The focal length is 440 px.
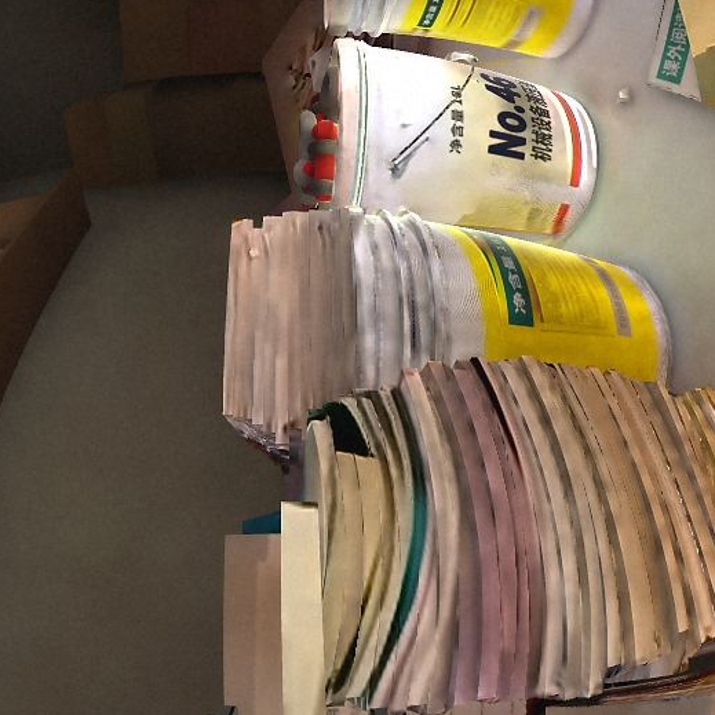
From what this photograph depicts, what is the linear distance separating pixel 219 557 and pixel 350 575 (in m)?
0.961

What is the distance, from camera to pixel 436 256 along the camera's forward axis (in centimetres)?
40.2

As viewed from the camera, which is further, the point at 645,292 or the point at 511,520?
the point at 645,292

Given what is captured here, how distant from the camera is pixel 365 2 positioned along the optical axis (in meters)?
0.492

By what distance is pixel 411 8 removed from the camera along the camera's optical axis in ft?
1.668

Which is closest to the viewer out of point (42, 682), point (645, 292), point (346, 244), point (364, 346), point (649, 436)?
point (649, 436)

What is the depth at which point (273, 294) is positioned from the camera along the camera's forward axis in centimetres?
37.6

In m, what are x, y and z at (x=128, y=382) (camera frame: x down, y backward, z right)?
(0.066, -1.337, -0.760)

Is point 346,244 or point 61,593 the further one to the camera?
point 61,593

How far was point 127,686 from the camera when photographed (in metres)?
0.737

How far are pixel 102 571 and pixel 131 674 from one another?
0.289m

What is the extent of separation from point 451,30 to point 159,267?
1551 mm

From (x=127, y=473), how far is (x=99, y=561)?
27.5cm

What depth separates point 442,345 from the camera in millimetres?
381

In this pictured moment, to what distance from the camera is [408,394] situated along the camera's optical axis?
0.270m

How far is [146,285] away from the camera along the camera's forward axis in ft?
5.464

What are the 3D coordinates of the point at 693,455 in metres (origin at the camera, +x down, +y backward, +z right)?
(0.065, -0.275, 0.268)
